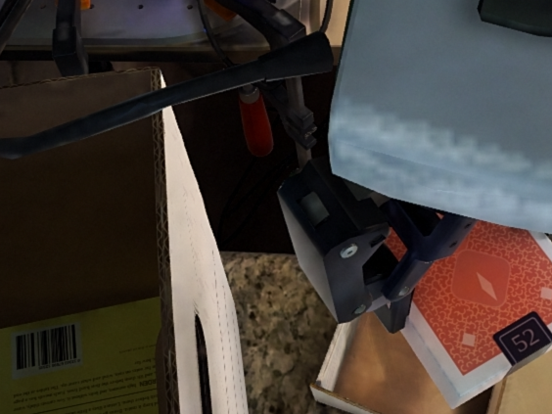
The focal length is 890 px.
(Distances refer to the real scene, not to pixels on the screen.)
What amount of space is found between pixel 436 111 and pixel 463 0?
0.067 ft

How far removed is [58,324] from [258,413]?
0.478ft

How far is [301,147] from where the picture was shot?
2.545 ft

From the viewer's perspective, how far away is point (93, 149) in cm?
47.3

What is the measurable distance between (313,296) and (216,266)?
0.392 ft

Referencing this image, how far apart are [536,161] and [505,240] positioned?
0.678ft

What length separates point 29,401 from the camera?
0.568 metres

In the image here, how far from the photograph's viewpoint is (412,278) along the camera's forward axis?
0.964ft

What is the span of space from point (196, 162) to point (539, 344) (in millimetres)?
1450

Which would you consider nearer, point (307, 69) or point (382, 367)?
point (307, 69)

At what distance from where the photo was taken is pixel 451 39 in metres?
0.148

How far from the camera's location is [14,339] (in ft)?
1.943

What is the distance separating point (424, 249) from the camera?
11.00 inches

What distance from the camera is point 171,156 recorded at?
0.421 metres

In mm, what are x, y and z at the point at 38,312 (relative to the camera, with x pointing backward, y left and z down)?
(-612, 161, 72)

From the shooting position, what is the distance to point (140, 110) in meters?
0.198

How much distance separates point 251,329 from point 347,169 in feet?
1.589

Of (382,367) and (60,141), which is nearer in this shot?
(60,141)

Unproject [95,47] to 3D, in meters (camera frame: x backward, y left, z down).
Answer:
(-0.706, 0.143, -0.126)

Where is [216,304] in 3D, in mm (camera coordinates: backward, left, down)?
(-509, 34, 56)
